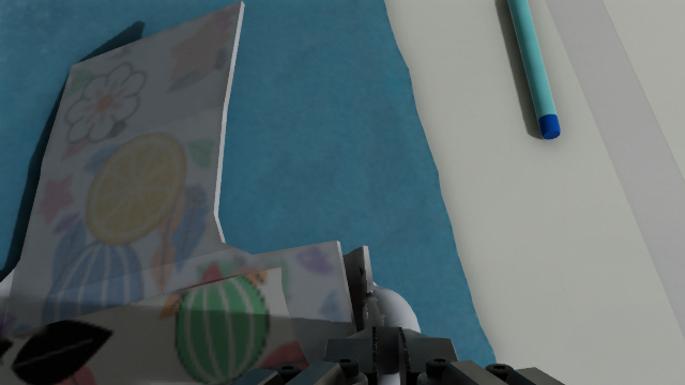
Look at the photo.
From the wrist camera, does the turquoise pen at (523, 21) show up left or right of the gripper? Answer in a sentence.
The lateral correction needed for the turquoise pen at (523, 21) is to the right.
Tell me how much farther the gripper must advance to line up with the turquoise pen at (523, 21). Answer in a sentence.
Measured along the approach axis, the fingertips are short of the turquoise pen at (523, 21) by 20.4 centimetres.
